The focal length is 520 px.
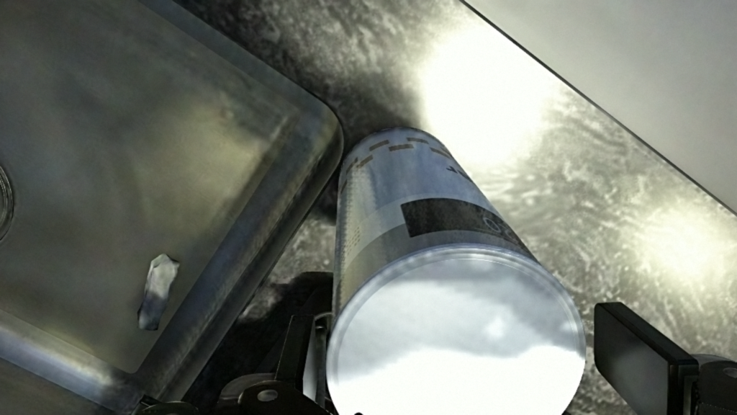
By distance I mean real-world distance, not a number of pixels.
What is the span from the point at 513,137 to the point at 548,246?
78mm

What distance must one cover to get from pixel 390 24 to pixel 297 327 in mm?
201

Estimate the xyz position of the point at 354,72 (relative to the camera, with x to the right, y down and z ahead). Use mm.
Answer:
(-8, -77, 294)

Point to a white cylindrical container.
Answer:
[404, 264]

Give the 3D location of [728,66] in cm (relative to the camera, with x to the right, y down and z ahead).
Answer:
(80.0, -31.3, 114.9)

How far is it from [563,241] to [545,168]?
0.053 metres

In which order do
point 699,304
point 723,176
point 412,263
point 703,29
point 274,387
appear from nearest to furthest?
point 274,387 < point 412,263 < point 699,304 < point 703,29 < point 723,176

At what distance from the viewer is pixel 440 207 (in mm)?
169

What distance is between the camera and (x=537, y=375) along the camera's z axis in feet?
0.495

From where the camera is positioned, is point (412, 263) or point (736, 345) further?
point (736, 345)

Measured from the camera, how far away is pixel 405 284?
139 millimetres

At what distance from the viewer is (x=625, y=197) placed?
12.86 inches

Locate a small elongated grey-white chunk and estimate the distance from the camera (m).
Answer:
(166, 274), 0.482 m

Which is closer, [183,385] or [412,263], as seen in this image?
[412,263]

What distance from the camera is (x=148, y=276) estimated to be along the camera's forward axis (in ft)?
1.604

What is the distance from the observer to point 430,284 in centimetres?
14.0

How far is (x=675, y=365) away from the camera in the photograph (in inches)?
4.66

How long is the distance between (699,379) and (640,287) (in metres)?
0.269

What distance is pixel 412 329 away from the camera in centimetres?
14.4
